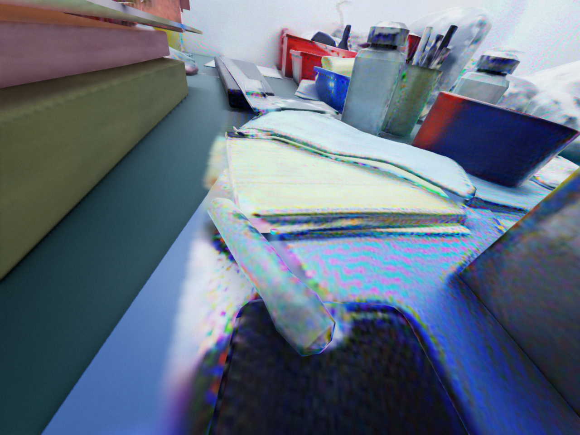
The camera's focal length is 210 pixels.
Camera-to-white bottle located at (x=379, y=77) range, in centimeters? Answer: 28.7 cm.
Estimate how far from the lens the pen holder located at (x=423, y=79) is. (in centimeters) Answer: 32.0 cm.
What's the depth of the pale grey rod located at (x=288, y=292) in this frame, in centimeters? Answer: 7.4 cm.
Between the surface at (x=492, y=410) and the pale blue cloth located at (x=378, y=149), what's closest to the camera? Answer: The surface at (x=492, y=410).
